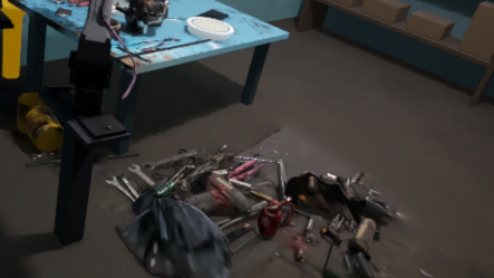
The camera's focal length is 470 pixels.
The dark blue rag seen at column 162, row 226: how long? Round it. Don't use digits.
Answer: Thirty-one centimetres
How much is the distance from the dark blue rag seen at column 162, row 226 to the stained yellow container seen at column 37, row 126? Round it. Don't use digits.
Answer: Fifty-three centimetres
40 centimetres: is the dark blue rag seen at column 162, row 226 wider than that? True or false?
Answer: False
